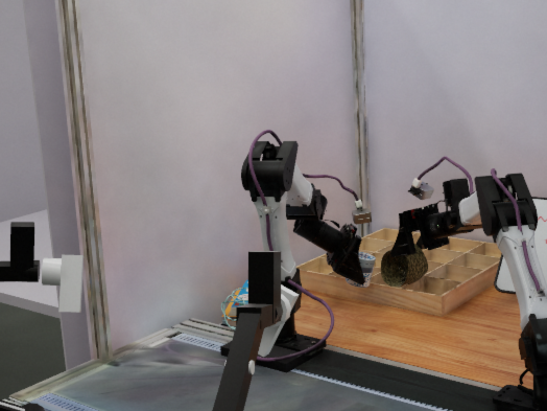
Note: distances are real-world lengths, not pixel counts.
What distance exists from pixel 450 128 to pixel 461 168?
1.733 ft

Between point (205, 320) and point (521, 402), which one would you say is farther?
point (205, 320)

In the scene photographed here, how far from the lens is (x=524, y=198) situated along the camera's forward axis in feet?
5.72

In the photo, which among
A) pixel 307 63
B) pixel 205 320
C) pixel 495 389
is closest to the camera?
pixel 495 389

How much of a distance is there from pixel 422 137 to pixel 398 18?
13.42 inches

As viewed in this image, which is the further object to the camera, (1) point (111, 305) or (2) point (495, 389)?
(1) point (111, 305)

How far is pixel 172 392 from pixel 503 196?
0.76 metres

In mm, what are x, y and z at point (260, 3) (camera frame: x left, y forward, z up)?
(33, 2307, 510)

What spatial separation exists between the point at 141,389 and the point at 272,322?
892 mm

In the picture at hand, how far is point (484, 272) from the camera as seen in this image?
7.459ft

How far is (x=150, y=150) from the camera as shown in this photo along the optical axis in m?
2.07

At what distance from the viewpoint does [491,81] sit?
7.912ft

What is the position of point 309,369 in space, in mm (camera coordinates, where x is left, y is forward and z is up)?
(-74, 1879, -334)

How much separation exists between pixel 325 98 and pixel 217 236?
55.2cm

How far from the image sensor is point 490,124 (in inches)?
96.09

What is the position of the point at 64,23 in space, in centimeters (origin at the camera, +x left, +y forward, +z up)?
(41.8, 183.3, 36.3)

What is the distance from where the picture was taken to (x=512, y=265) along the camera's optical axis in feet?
5.54

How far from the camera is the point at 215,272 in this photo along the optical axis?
2.28 metres

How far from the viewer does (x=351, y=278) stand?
85.05 inches

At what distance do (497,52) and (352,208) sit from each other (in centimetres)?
63.9

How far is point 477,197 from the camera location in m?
1.79

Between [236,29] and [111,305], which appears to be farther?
[236,29]

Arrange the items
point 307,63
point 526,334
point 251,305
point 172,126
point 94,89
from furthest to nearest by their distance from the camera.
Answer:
point 307,63
point 172,126
point 94,89
point 526,334
point 251,305
